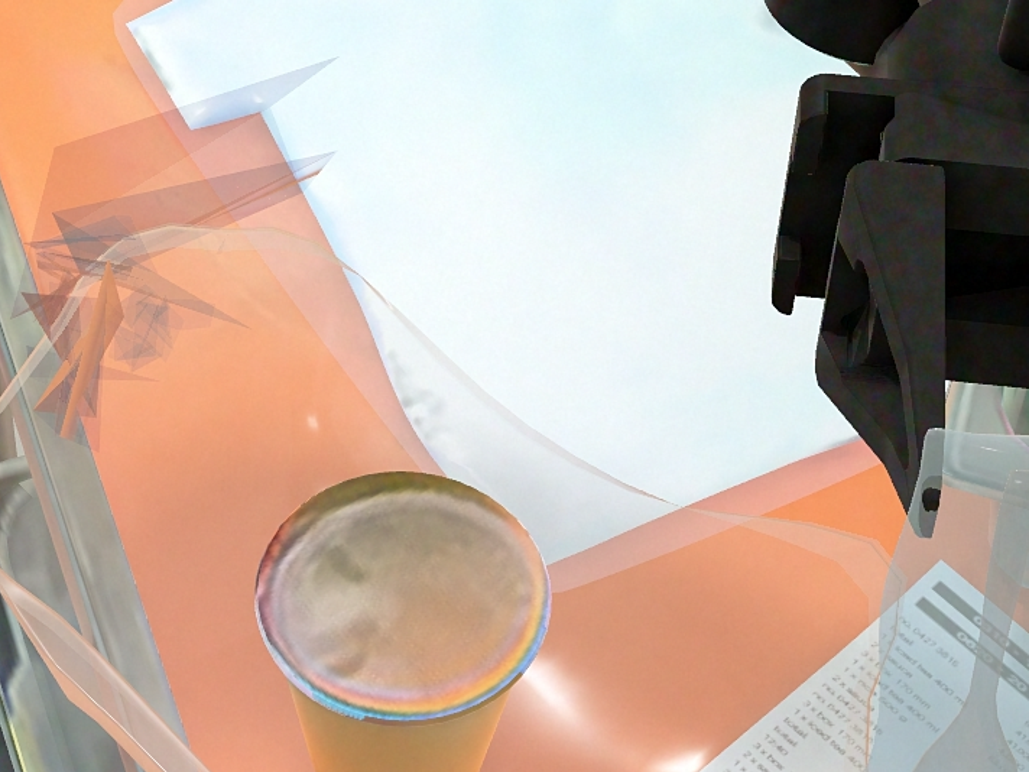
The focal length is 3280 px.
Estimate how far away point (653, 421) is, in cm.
117.2
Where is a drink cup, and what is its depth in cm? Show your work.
Pixel: (409, 672)
Endpoints: (257, 572), (508, 696)
Apparent size = √((508 - 257)² + (696 - 572)²) = 280 px
True size ≈ 8.9 cm
Depth = focal length × true size / apparent size = 3280 × 8.9 / 280 = 104.3 cm
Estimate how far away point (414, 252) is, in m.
1.220
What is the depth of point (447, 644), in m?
1.016
